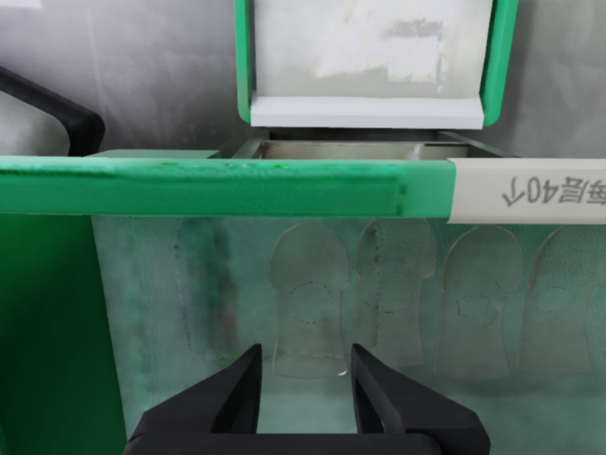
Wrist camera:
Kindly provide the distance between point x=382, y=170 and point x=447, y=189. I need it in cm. 1.8
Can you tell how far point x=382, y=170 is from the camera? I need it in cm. 11.0
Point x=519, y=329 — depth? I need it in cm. 21.5
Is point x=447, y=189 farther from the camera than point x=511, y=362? No.
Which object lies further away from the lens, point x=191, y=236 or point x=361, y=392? point x=191, y=236
